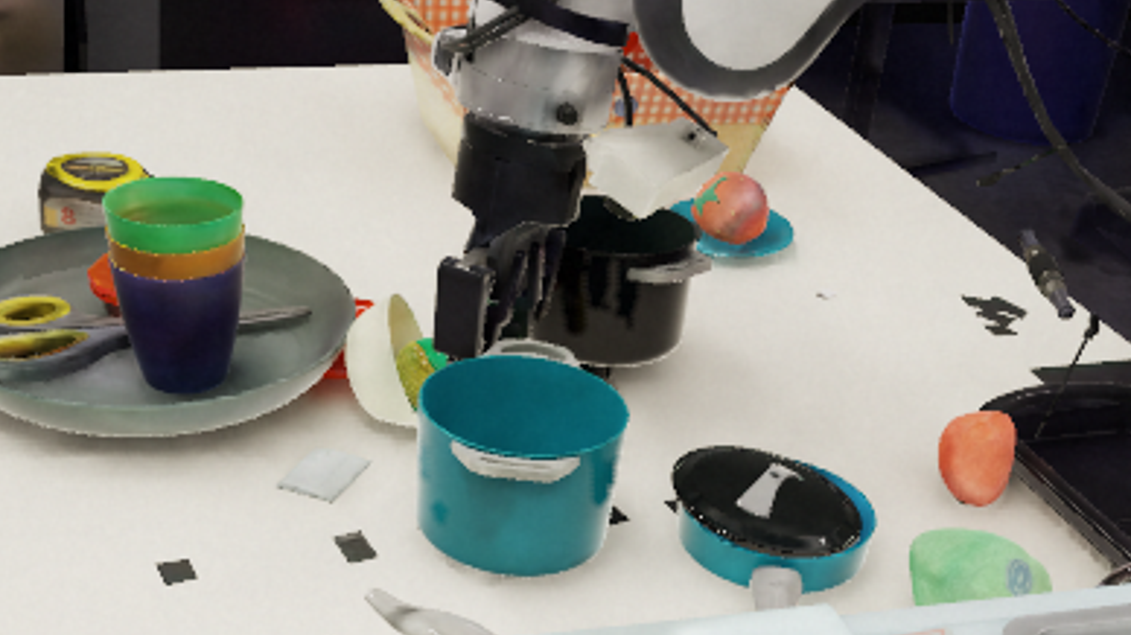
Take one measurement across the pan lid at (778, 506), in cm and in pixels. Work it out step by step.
Physical size ≈ 11.1 cm
Edges: (673, 472), (859, 533)
Size in the image = sqrt((859 - 673)^2 + (533 - 472)^2) = 196 px
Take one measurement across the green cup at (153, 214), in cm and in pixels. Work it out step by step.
Physical size ≈ 7.4 cm
Edges: (104, 214), (241, 214)
Size in the image = 241 - 104 = 137 px
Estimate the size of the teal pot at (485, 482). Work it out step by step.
Physical size ≈ 10.9 cm
Edges: (417, 456), (620, 461)
Size in the image = sqrt((620 - 417)^2 + (461 - 456)^2) = 203 px
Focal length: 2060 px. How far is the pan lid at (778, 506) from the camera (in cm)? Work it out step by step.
Distance = focal length * physical size / size in the image = 2060 * 11.1 / 196 = 116.7 cm
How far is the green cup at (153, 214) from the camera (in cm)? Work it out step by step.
Distance = focal length * physical size / size in the image = 2060 * 7.4 / 137 = 111.3 cm
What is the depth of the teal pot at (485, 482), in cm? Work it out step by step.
Distance = focal length * physical size / size in the image = 2060 * 10.9 / 203 = 110.6 cm
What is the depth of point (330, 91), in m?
1.673
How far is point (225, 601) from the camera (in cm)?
105.9
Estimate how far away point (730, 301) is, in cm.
145.0
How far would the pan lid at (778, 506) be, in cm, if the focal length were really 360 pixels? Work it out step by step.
Distance = focal length * physical size / size in the image = 360 * 11.1 / 196 = 20.4 cm
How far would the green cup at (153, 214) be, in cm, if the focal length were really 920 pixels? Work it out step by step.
Distance = focal length * physical size / size in the image = 920 * 7.4 / 137 = 49.7 cm
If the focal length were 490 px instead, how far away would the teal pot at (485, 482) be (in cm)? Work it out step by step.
Distance = focal length * physical size / size in the image = 490 * 10.9 / 203 = 26.3 cm
